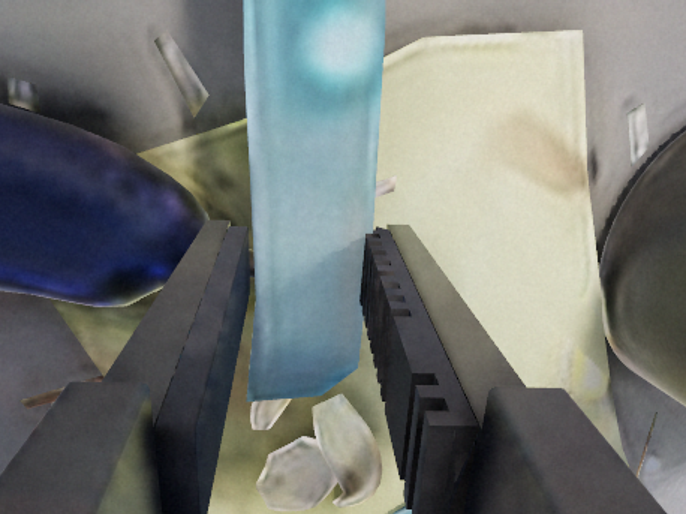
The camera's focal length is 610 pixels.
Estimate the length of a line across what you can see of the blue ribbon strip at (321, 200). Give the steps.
True size ≈ 1.8 cm
Opposite edges: (251, 200), (374, 200)
Apparent size = 374 - 251 = 123 px
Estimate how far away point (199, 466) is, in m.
0.05
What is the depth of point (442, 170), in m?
0.14
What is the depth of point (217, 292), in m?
0.07
